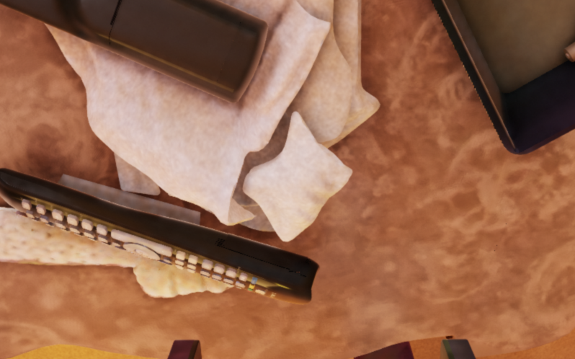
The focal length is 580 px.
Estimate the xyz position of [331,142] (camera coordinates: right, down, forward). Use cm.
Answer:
(2.9, -2.5, 38.2)

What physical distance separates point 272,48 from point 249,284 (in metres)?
0.154

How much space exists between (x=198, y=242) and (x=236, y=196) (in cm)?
4.1

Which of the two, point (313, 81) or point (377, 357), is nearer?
point (313, 81)

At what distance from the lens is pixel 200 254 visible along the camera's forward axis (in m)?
0.373

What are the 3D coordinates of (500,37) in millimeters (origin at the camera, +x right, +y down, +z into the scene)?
(137, -91, 366)

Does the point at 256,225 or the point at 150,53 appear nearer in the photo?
the point at 150,53

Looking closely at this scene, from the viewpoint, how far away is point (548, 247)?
17.30 inches

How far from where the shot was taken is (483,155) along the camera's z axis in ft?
1.330

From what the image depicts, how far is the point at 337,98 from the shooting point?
0.341m

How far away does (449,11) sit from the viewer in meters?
0.334

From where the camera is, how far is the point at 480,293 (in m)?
0.457

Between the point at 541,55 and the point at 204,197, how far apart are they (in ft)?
0.770

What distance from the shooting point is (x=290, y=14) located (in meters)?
0.335

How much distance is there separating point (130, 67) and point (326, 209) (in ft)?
0.552

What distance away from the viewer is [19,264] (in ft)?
1.443

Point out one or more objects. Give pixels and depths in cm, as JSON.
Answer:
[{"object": "black remote control", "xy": [76, 3], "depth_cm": 31.8}]

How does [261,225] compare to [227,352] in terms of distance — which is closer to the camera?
[261,225]
